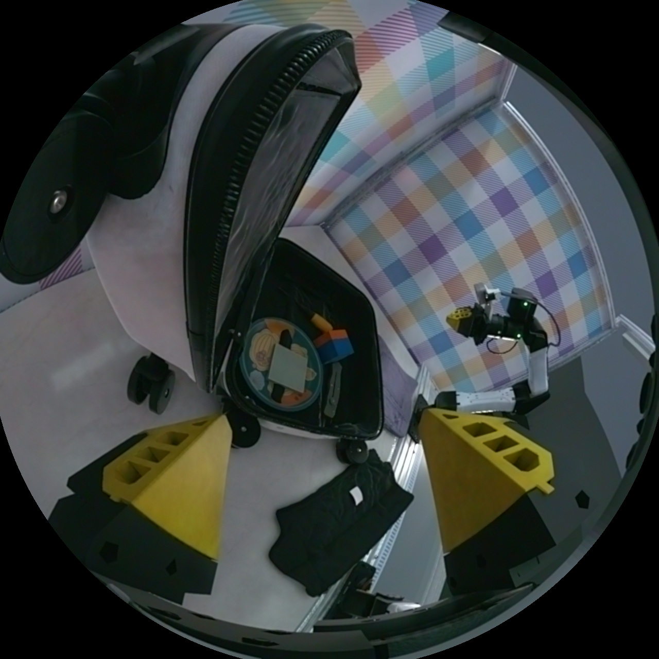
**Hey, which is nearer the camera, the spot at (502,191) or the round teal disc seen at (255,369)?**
round teal disc seen at (255,369)

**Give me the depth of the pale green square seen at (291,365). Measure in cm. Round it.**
43

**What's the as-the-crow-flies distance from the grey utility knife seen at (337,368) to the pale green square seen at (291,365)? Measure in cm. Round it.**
13

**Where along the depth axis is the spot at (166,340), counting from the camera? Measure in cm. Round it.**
13

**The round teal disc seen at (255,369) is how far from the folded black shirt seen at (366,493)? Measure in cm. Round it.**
35

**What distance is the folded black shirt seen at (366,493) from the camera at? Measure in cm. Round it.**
42

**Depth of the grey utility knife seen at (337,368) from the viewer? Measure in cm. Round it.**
52

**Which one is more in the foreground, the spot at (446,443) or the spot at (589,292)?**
spot at (446,443)

